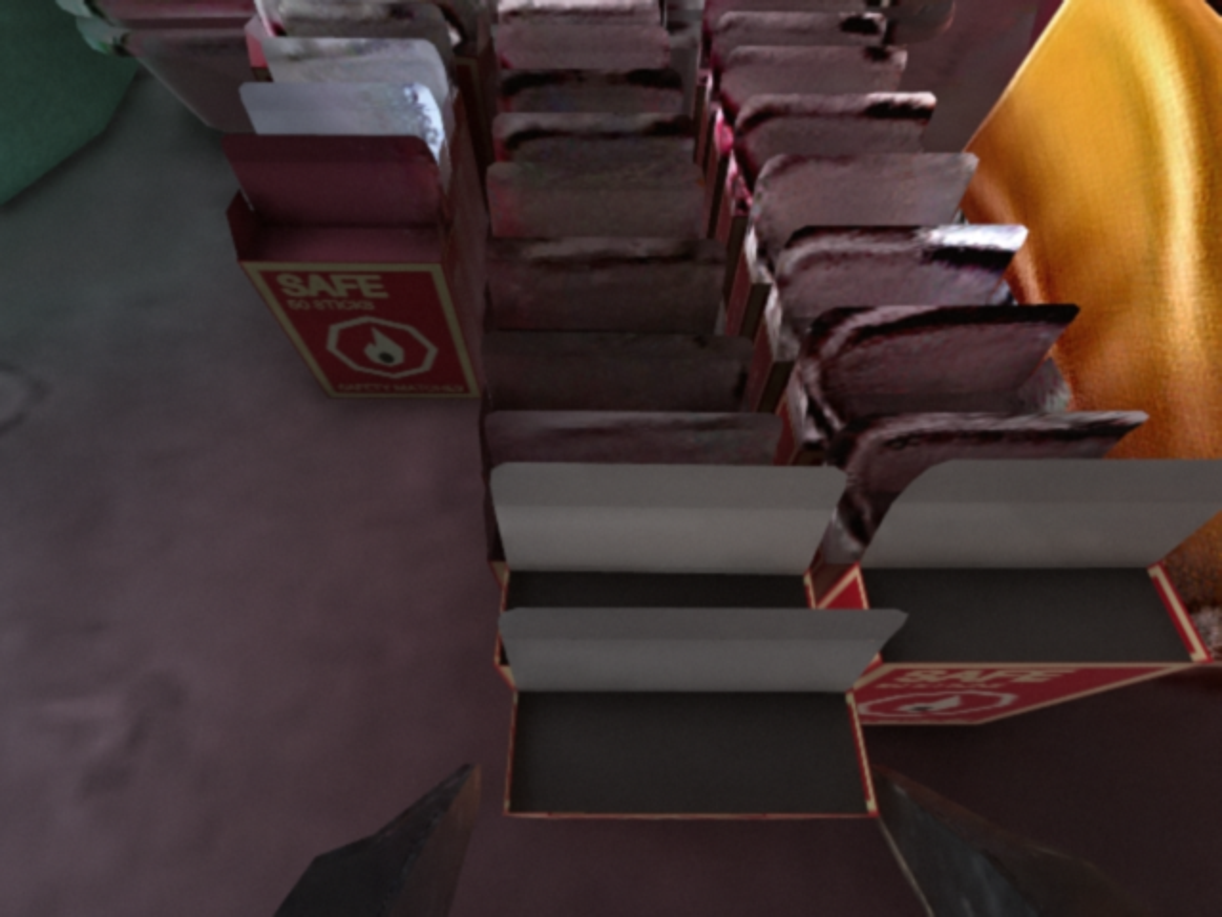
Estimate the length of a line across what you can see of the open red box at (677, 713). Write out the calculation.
Real size ≈ 6.0 cm
Opposite edges: (511, 713), (858, 713)
Apparent size = 858 - 511 = 347 px
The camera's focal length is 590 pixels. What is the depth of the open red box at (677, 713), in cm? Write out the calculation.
Distance = focal length × real size / apparent size = 590 × 6.0 / 347 = 10.2 cm
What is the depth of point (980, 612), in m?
0.11
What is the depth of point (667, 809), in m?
0.09
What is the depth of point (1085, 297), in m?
0.18
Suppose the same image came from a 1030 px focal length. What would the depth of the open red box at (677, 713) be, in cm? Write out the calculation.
Distance = focal length × real size / apparent size = 1030 × 6.0 / 347 = 17.8 cm
